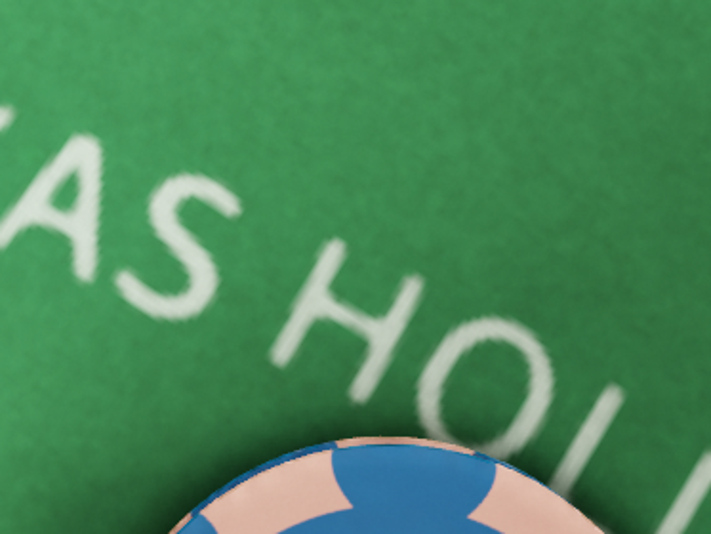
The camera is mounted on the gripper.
please estimate depth for the spot at pixel 643,39
approximately 11.5cm
From this vantage point, how far off is the spot at pixel 302,231?
approximately 11.3cm
Give me the range from the camera to the spot at pixel 117,218.
approximately 11.3cm
Estimate how far from the lens the spot at pixel 492,414 is.
approximately 11.1cm
